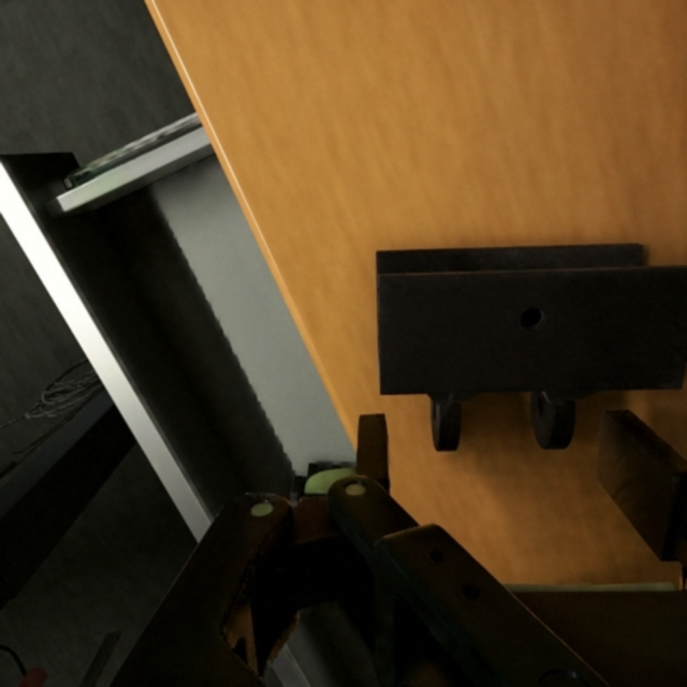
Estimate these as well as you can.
What distance separates the black bracket at x=439, y=298 from the camera? (Unit: cm) Roughly is fine.
14

Which of the point at x=499, y=73 and the point at x=234, y=256 is at the greater distance from the camera?
point at x=234, y=256

In terms of distance from the camera, does the point at x=89, y=604 exceed the point at x=426, y=632? True or false?
True.

Can you tell me whether the point at x=588, y=78 or the point at x=53, y=222 is closer to the camera?
point at x=588, y=78

how far away is the point at x=85, y=649 from the camera in this shot
(Unit: cm) Roughly is fine.
147

What is the distance between the black bracket at x=439, y=298 and the point at x=426, y=632, measured point to point? (Unit: cm) Roughly is fine.
7

Distance between the point at x=588, y=78 and the point at x=234, y=256 please
(Unit: cm) Roughly is fine.
30

How far is the point at x=499, y=73 from the point at x=53, y=222? (Unit: cm) Roughly is fine.
29

